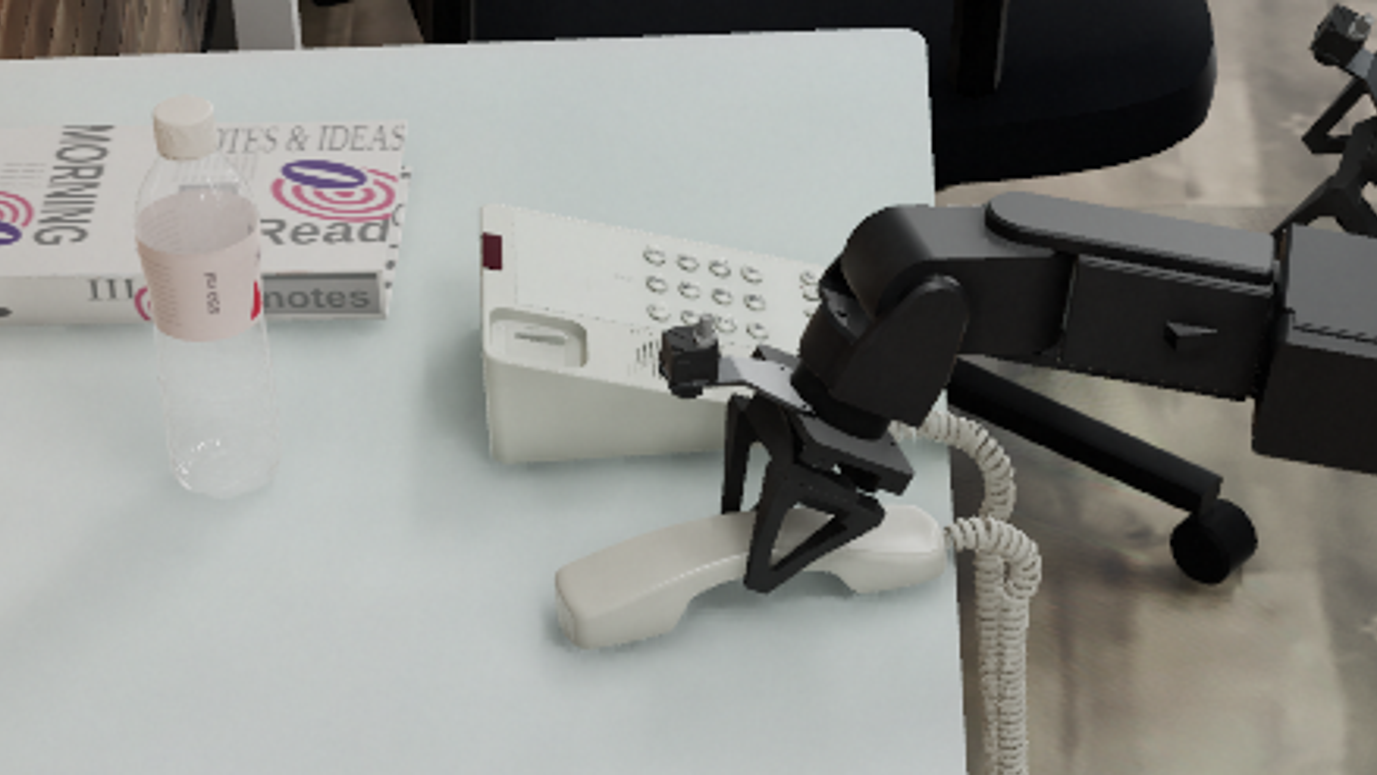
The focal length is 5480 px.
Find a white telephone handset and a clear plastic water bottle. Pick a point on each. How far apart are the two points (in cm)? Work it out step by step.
White telephone handset: at (672, 569), depth ≈ 283.2 cm
Clear plastic water bottle: at (205, 277), depth ≈ 287.5 cm
Offset across the image ≈ 29.1 cm
Depth offset = 287.5 − 283.2 = 4.3 cm
Distance = √(offset across the image² + depth offset²) = √(29.1² + 4.3²) = 29.4 cm
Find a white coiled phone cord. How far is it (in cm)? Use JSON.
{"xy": [1002, 760], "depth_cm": 299.8}
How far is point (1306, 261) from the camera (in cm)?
279.3
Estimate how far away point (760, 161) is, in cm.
324.2
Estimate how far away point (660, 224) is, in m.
3.19
